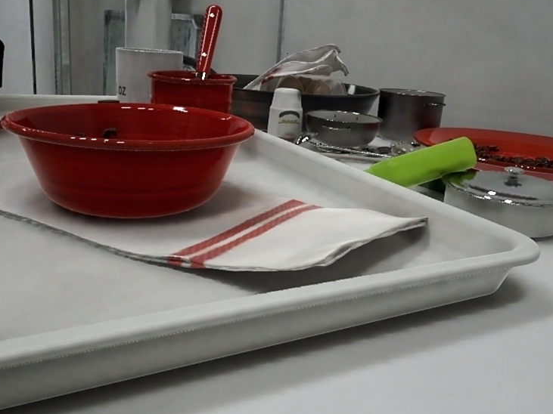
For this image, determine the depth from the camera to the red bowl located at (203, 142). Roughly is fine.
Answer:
32 centimetres
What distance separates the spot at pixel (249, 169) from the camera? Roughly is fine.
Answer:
51 centimetres
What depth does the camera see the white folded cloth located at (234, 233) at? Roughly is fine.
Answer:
33 centimetres
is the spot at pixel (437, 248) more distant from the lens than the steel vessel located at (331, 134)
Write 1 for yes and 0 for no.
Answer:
0
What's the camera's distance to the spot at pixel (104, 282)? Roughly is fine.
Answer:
27 centimetres
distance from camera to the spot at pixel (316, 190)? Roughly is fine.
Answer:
45 centimetres
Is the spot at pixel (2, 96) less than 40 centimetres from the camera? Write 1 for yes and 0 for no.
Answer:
0
